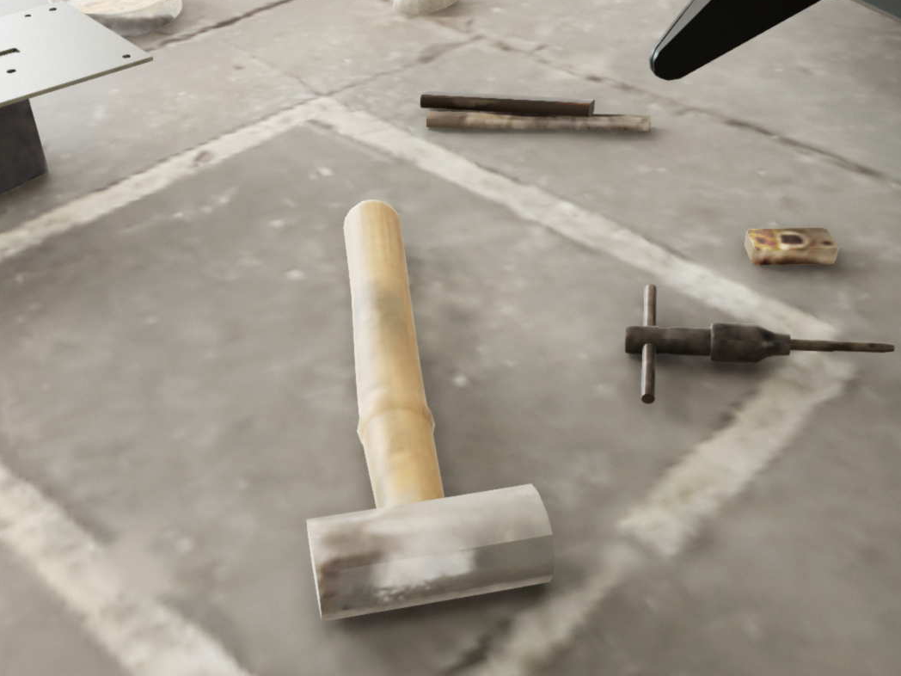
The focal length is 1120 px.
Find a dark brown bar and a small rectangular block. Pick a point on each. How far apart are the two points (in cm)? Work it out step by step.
Dark brown bar: pixel (467, 99), depth ≈ 65.4 cm
Small rectangular block: pixel (797, 247), depth ≈ 52.7 cm
Offset across the image ≈ 17.9 cm
Depth offset = 65.4 - 52.7 = 12.7 cm
Distance = √(offset across the image² + depth offset²) = √(17.9² + 12.7²) = 21.9 cm
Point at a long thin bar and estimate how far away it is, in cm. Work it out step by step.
Pixel: (641, 119)
Opposite edges: (426, 119), (650, 122)
Apparent span = √((650 - 426)² + (122 - 119)²) = 224 px
Real span ≈ 12.9 cm
Depth = focal length · real span / apparent span = 1120 · 12.9 / 224 = 64.5 cm
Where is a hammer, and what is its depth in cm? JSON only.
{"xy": [435, 537], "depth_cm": 35.6}
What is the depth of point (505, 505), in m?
0.37
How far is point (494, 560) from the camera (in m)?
0.36
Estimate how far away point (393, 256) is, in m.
0.50
